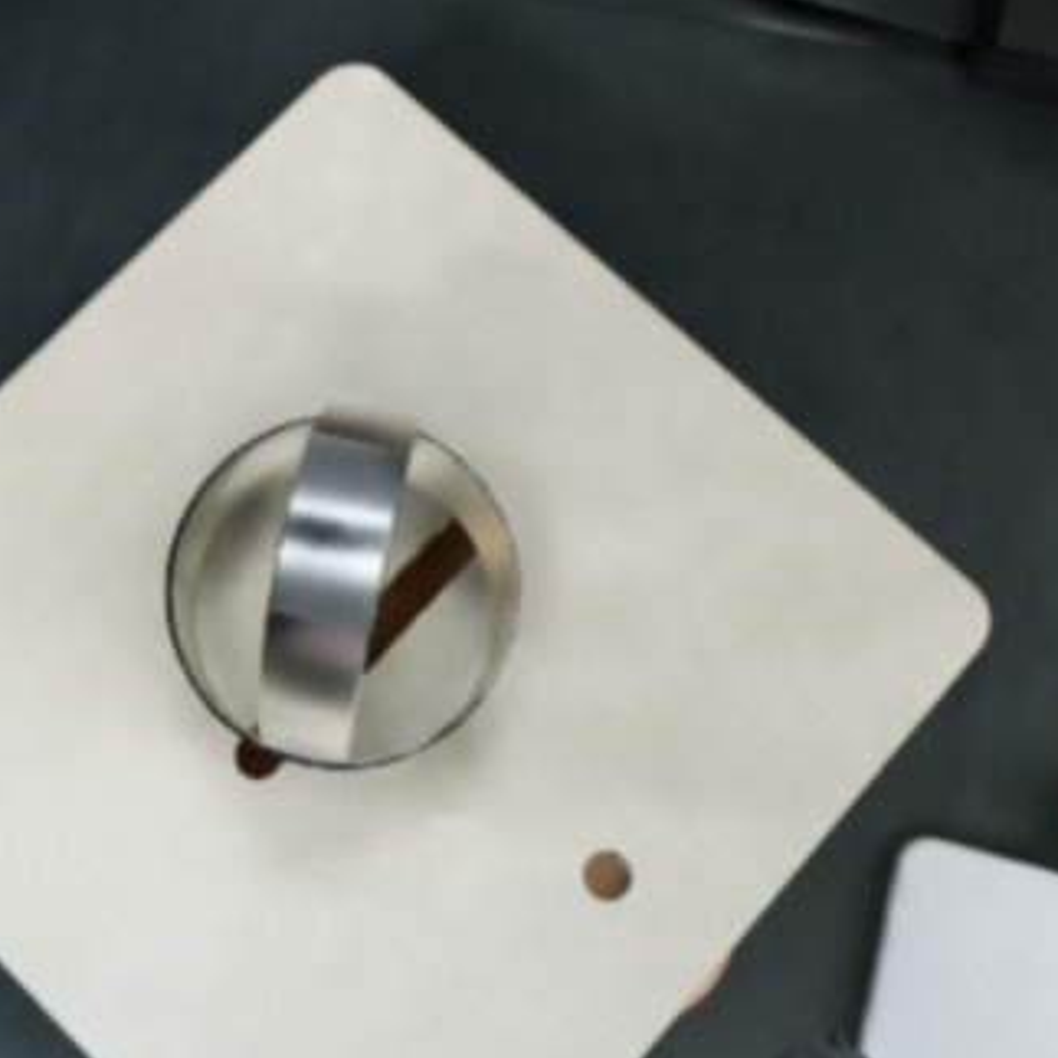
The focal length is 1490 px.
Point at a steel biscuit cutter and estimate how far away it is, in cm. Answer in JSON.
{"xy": [332, 597], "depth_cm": 16.2}
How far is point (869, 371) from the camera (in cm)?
36.8
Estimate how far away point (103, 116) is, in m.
0.38
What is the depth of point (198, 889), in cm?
23.3
